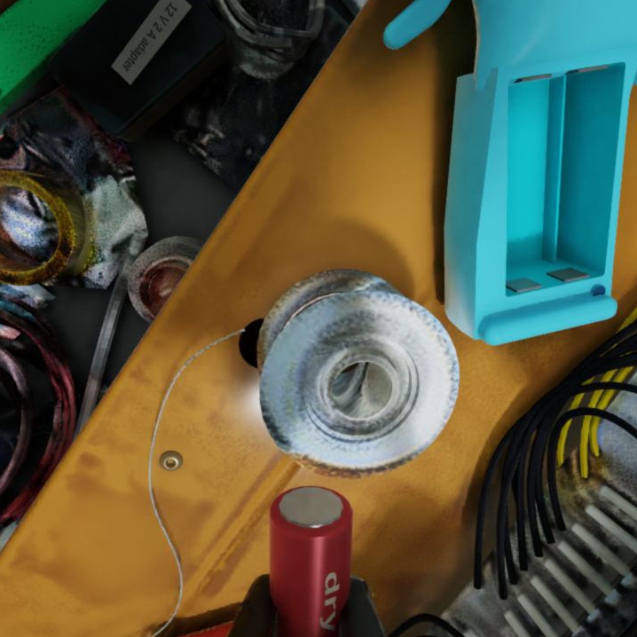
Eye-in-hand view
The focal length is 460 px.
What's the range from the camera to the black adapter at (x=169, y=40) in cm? 19.9
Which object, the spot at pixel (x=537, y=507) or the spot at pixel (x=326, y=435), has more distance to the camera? spot at pixel (x=537, y=507)
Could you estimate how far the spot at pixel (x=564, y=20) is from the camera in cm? 10.2
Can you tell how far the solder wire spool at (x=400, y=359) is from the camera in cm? 13.0
